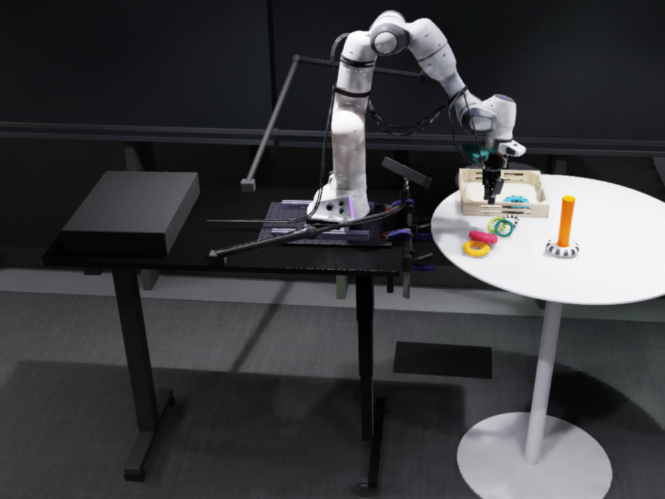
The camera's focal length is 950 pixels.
Please tell me the depth of the orange post at 561,250 as seen from the camera. (Unit: meters) Return JSON.
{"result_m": 3.07}
In this image, is the spot at pixel 206,193 over 2.1 m away from the camera? Return JSON.
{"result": true}
Distance of the spot at pixel 502,160 from the lens? (Unit: meters) Return JSON.
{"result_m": 3.10}
Camera distance of the spot at pixel 369,337? (Unit: meters) Return JSON.
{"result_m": 3.51}
